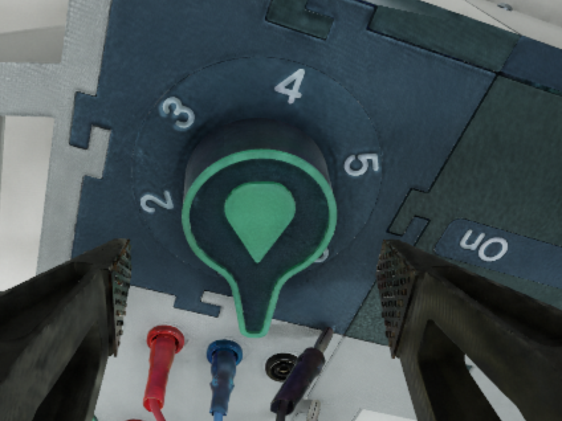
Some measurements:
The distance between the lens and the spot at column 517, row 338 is 8.7 cm.
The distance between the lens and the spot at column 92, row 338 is 11.4 cm.
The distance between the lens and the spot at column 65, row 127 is 15.3 cm.
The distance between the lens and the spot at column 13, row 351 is 7.5 cm.
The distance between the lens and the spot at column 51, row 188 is 16.3 cm.
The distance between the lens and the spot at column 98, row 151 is 15.8 cm.
